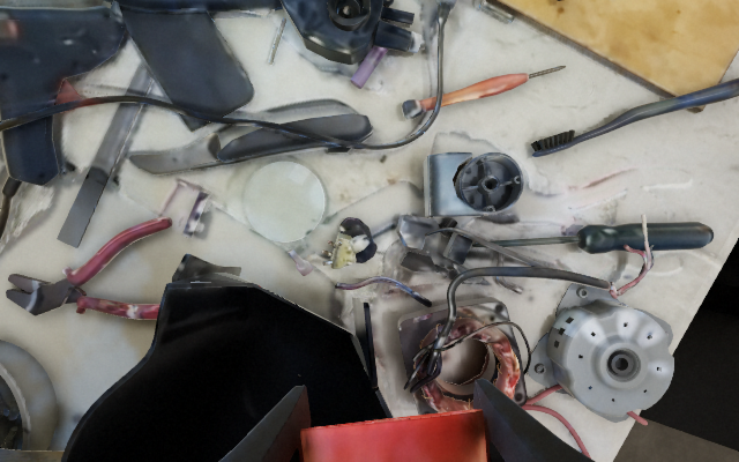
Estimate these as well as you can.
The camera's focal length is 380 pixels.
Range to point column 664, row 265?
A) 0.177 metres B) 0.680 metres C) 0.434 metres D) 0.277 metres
D
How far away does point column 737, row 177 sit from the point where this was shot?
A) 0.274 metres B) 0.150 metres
A
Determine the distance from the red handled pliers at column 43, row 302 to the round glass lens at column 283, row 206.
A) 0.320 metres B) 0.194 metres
B
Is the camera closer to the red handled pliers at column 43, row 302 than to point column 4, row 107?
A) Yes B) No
B
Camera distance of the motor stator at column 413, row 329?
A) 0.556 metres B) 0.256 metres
B
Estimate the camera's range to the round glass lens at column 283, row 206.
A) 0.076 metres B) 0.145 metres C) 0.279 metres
C
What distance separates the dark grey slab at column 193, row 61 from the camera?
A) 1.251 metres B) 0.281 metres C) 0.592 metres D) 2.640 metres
B
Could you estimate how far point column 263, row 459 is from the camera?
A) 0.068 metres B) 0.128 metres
A
